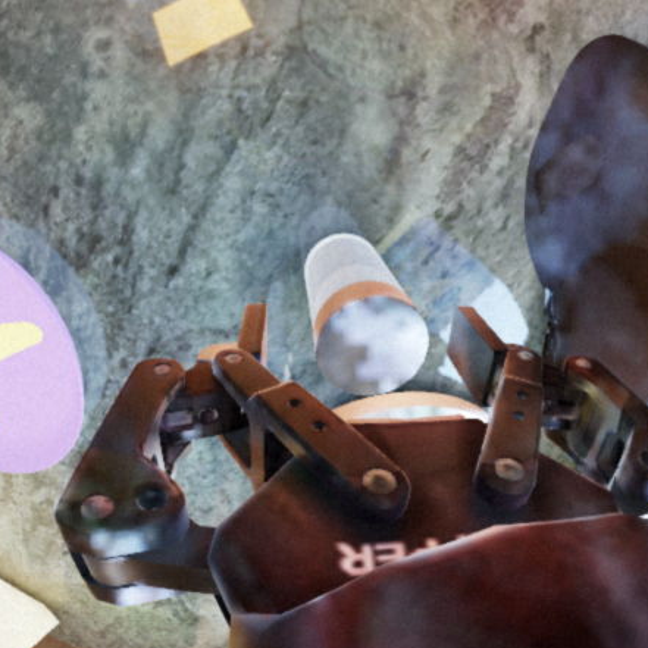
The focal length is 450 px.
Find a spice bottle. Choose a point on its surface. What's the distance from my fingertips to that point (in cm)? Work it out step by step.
Where the fingertips would meet: at (356, 322), depth ~ 17.4 cm
Spice bottle: at (335, 266), depth ~ 19.6 cm
Ahead = object depth - fingertip depth = 19.6 - 17.4 = 2.2 cm
Right of the fingertips ~ -0.6 cm
Down from the fingertips ~ -2.3 cm
Straight-line distance = sqrt(ahead**2 + right**2 + down**2) = sqrt(2.2**2 + (-0.6)**2 + (-2.3)**2) = 3.2 cm
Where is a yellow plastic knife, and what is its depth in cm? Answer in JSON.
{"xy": [27, 334], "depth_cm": 21.4}
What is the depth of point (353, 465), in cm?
7.6
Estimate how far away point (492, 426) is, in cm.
8.5
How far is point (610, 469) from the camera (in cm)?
9.9
